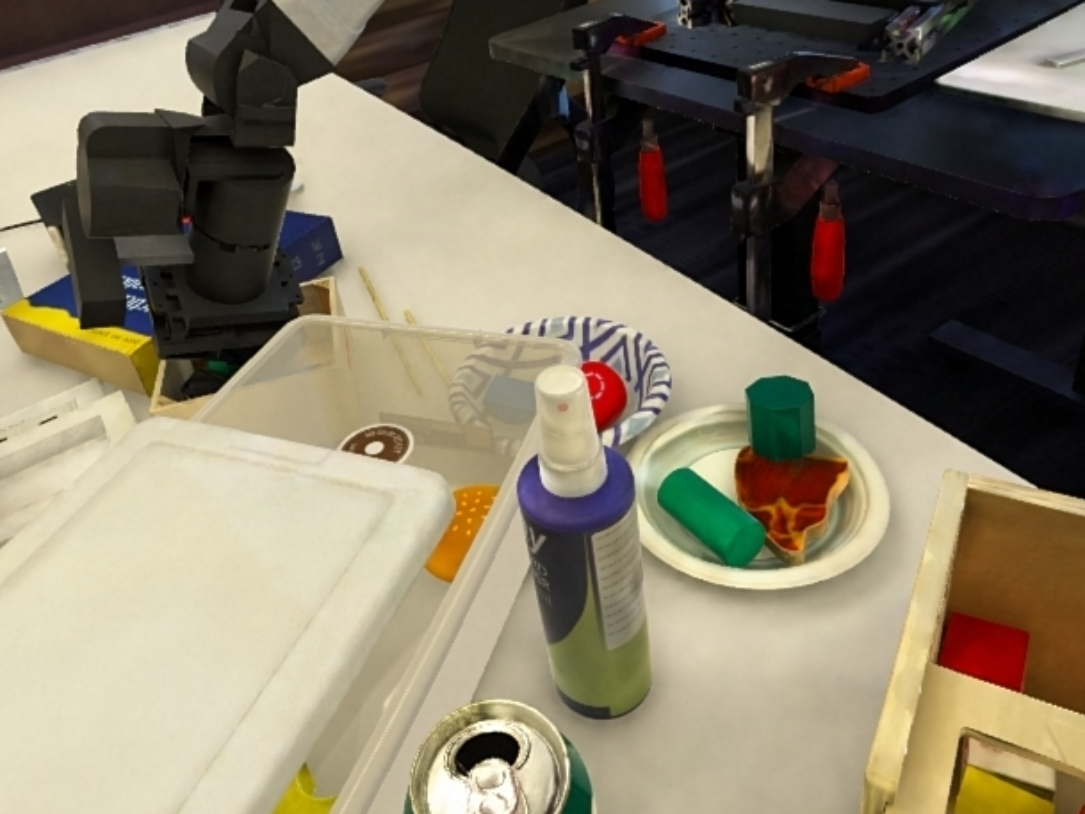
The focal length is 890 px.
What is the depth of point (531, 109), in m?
1.131
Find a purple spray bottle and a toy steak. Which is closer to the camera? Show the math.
Purple spray bottle: at (579, 540), depth ≈ 36.4 cm
Toy steak: at (790, 528), depth ≈ 49.2 cm
Compare the depths: 36.4 < 49.2
Closer to the camera: purple spray bottle
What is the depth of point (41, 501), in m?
0.592
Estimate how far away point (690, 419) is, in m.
0.582
